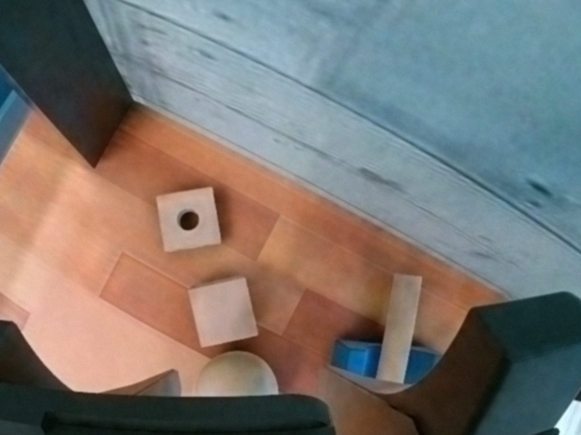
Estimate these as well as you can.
How big is the gap between the gripper tips and the square block seen at <170, 204>?
Answer:
10.3 cm
How far off is the pale wooden stick seen at <392, 365> from the hand's fingertips?
Answer:
9.5 cm
Would the hand remain short of the wooden cube seen at <224, 309> following a 3.9 cm forward move along its axis? Return a boolean.
Answer:
True
Horizontally speaking, is the wooden cube seen at <224, 309> right of the tool tip? Return a boolean.
Answer:
False
Work out how much the end effector should move sideways and vertically to point at the spot at <109, 191>.
Answer:
Left: 7.6 cm and up: 2.4 cm
How much distance separates the camera from the spot at <298, 263>?
Answer:
23.9 cm
In image terms, is the spot at <298, 263> left of the end effector? Return a boolean.
Answer:
False
